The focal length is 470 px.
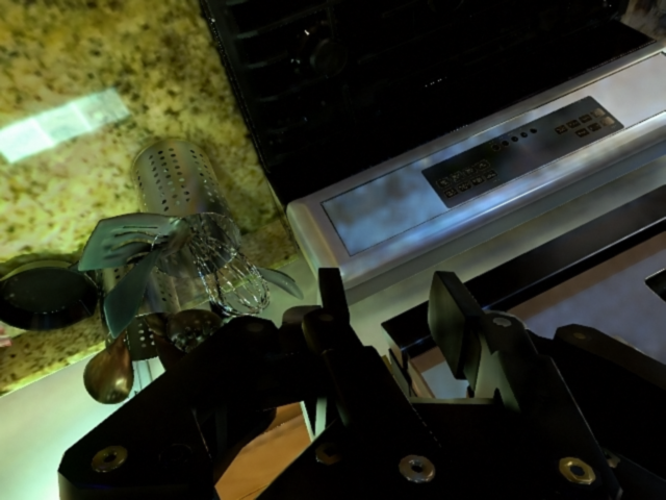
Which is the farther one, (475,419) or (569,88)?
(569,88)

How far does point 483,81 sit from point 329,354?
90.6 cm

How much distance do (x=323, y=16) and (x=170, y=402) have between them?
0.72 metres

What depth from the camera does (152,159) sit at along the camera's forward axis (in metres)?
0.69

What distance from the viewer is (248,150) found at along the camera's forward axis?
0.79 meters

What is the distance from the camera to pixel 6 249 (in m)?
0.74

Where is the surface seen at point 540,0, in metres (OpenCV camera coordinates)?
(0.373, -0.448, 0.847)

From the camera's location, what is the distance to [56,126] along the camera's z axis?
64.0cm

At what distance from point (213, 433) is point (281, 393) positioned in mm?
23

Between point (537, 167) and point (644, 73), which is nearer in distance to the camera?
point (537, 167)

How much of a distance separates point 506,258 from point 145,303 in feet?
1.96

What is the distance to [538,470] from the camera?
73mm

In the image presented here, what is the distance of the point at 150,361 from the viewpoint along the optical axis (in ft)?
2.66

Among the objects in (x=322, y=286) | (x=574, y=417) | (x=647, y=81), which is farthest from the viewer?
(x=647, y=81)

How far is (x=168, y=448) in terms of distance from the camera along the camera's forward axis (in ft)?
0.25

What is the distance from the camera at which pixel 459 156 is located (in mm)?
749

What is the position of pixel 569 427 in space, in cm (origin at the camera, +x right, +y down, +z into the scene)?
(4.1, 3.1, 8.2)
